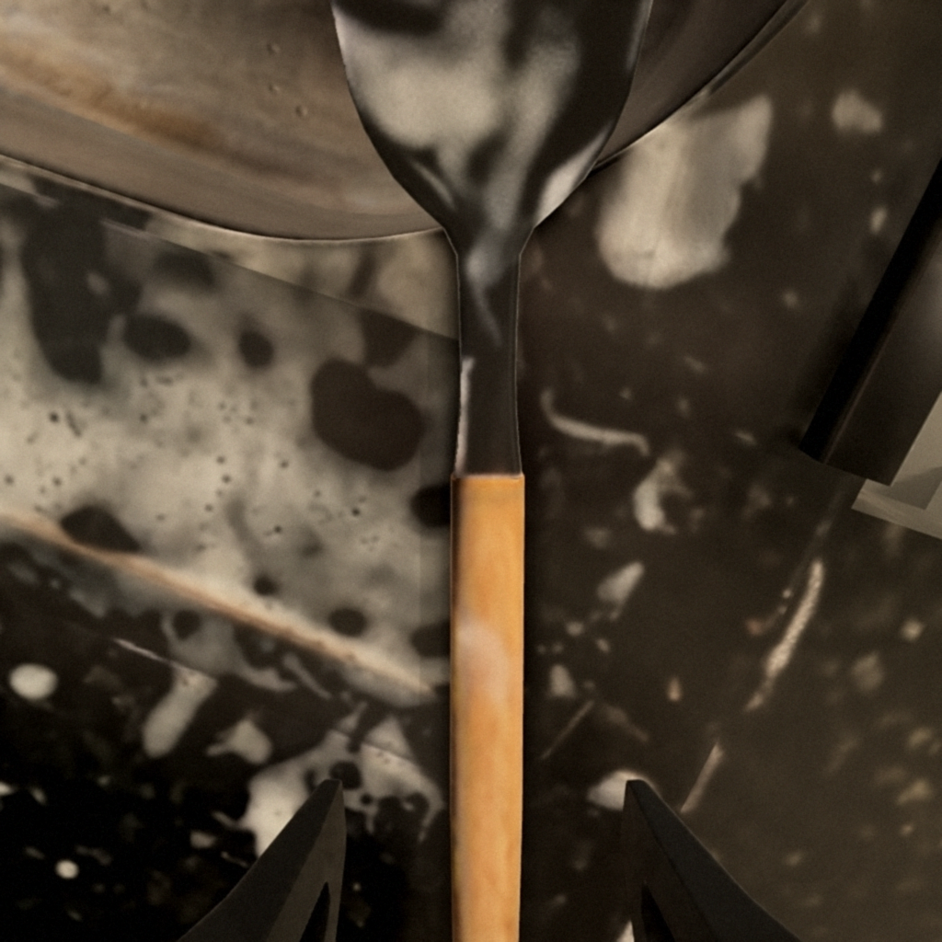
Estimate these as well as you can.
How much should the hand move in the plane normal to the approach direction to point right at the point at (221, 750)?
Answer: left by 7.4 centimeters, then down by 5.7 centimeters
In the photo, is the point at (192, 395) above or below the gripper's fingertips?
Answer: above
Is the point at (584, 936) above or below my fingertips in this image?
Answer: below
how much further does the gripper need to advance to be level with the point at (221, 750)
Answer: 7.3 centimeters
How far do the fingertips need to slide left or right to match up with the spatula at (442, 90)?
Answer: left by 0.8 centimeters
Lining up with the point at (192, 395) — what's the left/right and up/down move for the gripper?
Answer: left by 7.1 centimeters, then up by 4.7 centimeters
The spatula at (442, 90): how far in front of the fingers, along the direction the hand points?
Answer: 7.4 centimeters
